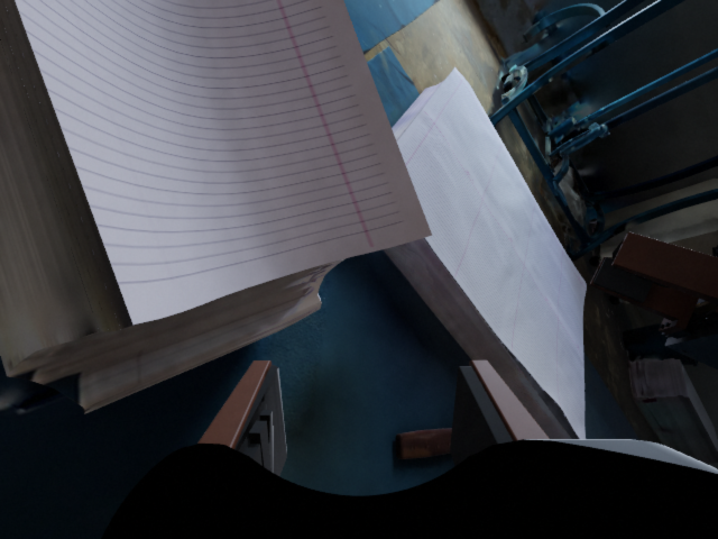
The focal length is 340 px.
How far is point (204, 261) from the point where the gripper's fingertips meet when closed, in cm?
15.1

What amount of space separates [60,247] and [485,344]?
27.72 inches

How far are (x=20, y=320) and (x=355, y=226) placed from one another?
20.2 cm

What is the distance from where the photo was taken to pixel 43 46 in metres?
0.139

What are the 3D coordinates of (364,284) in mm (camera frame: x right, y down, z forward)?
(9, 26, 592)

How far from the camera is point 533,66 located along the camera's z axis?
1399mm

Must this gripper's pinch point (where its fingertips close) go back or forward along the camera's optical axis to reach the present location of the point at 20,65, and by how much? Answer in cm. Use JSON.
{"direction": "forward", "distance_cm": 5.9}

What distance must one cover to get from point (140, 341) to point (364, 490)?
390 millimetres

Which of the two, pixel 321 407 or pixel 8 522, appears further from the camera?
pixel 321 407

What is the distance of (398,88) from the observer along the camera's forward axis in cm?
86.8

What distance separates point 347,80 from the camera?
263 mm

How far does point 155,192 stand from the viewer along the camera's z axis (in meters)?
0.178

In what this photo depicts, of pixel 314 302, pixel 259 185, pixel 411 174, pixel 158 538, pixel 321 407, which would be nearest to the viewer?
pixel 158 538

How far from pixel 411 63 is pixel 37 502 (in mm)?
1108

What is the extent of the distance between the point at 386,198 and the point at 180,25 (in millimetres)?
190

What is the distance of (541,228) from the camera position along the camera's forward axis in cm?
103.5

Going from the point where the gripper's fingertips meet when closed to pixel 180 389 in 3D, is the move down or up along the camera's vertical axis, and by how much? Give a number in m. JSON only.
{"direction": "down", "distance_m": 0.092}

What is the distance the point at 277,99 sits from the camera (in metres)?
0.260

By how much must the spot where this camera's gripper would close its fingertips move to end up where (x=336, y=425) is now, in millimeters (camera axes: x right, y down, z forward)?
(-35, 184, 394)

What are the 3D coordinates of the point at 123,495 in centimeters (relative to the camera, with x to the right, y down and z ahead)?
(-21.2, 20.4, 30.7)

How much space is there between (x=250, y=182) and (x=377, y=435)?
0.435m

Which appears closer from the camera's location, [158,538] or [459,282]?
[158,538]

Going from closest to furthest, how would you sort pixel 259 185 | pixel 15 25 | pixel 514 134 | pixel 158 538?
1. pixel 158 538
2. pixel 15 25
3. pixel 259 185
4. pixel 514 134

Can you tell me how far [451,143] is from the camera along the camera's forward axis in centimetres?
75.3

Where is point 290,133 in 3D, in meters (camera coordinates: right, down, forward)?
(-0.053, -0.104, 0.261)

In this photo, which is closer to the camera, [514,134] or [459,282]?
[459,282]

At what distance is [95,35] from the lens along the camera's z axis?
0.579ft
